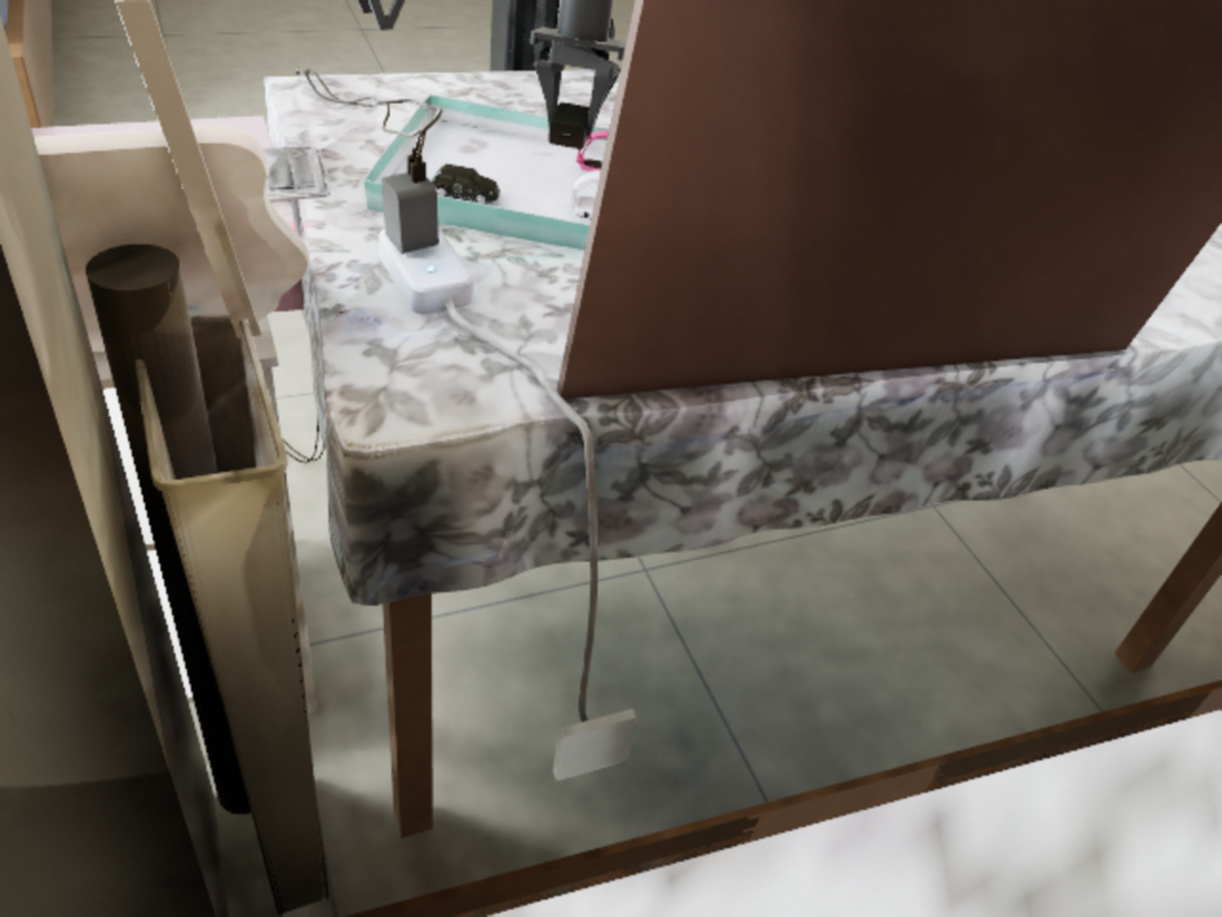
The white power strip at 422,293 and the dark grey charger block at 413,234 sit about 6.8 cm from each other.
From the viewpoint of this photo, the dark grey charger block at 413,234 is 100.6 cm away.
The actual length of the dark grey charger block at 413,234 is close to 8.4 cm.
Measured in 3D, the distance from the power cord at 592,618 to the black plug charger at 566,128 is 53.8 cm.
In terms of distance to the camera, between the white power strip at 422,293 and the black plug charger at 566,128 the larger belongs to the black plug charger.
